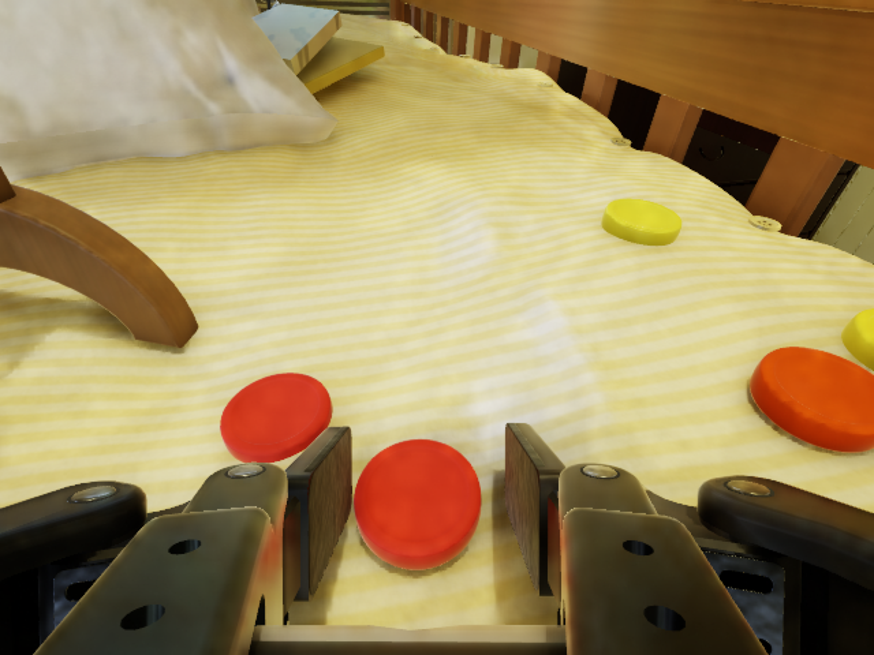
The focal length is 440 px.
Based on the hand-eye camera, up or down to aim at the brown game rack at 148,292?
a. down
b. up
b
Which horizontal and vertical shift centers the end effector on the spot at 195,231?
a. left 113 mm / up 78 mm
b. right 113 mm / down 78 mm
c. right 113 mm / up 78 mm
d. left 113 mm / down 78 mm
a
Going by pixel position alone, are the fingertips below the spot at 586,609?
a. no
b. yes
a
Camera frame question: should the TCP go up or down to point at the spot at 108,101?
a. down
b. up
b
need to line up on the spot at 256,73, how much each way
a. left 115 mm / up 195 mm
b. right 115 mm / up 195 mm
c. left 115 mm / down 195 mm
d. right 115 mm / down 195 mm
a
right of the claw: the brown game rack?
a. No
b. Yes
a
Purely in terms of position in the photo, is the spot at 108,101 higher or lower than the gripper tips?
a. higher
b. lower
a
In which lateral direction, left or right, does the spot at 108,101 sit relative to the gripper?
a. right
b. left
b
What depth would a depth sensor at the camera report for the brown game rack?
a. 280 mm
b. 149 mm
b
